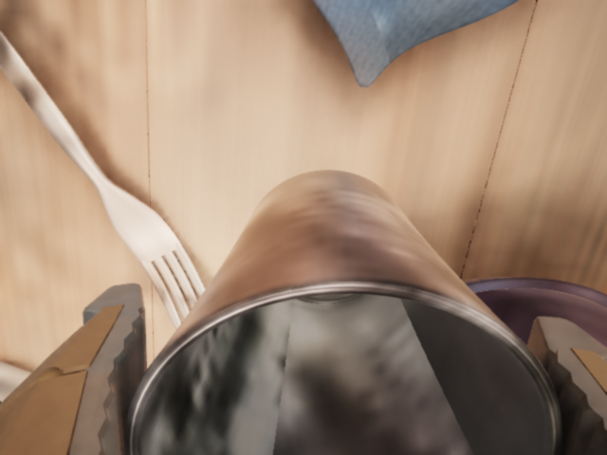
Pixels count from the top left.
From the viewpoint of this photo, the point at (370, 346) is 5.9in away.
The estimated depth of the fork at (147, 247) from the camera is 10.4in.
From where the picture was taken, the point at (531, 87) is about 9.2in away.
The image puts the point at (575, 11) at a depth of 8.6in.
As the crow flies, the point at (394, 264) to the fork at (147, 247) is 7.8in.
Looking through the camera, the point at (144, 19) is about 8.7in away.
